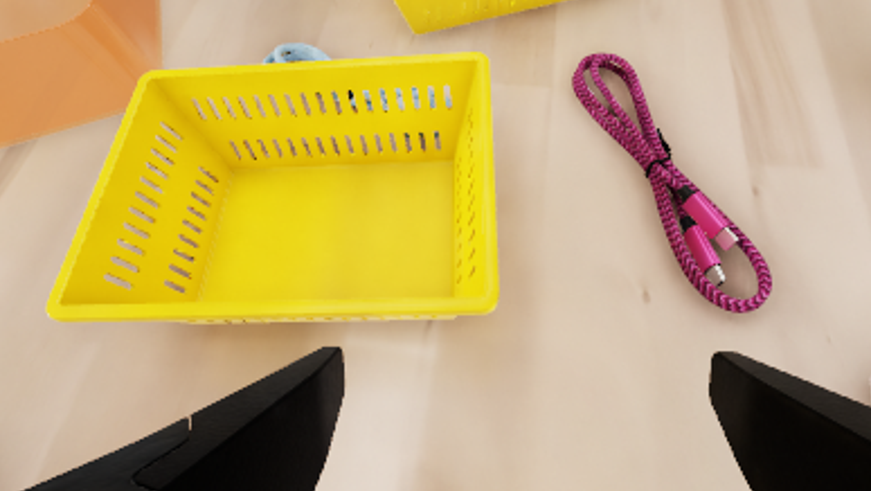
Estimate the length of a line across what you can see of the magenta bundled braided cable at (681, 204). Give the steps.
Physical size ~ 15.0 cm
Endpoints: (581, 58), (754, 310)
Size in the image = sqrt((754 - 581)**2 + (310 - 58)**2) = 306 px
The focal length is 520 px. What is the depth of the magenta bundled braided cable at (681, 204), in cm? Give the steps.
Distance = focal length * physical size / size in the image = 520 * 15.0 / 306 = 25.5 cm
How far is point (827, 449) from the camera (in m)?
0.070
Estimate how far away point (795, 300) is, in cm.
21.2
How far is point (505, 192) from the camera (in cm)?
24.9
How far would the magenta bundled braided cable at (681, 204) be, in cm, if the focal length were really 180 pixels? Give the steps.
Distance = focal length * physical size / size in the image = 180 * 15.0 / 306 = 8.8 cm
